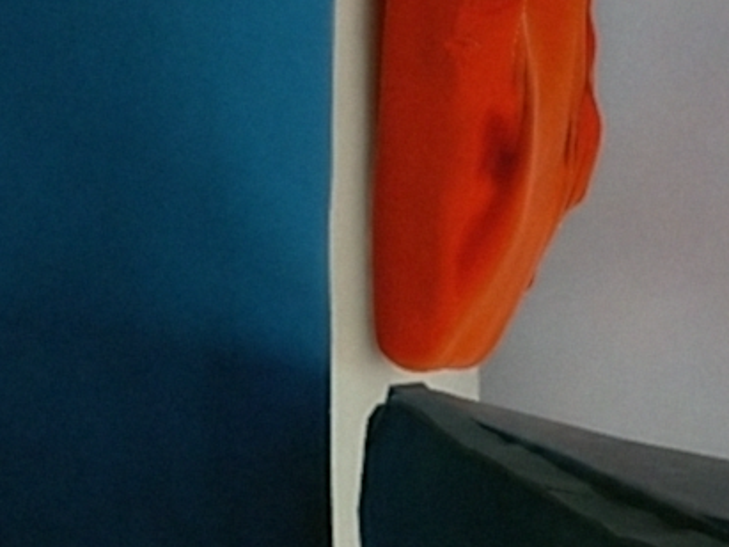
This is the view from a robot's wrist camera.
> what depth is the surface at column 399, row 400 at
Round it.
About 10 centimeters.
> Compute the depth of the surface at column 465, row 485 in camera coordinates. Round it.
About 8 centimeters.
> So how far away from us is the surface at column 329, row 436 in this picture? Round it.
About 12 centimeters.
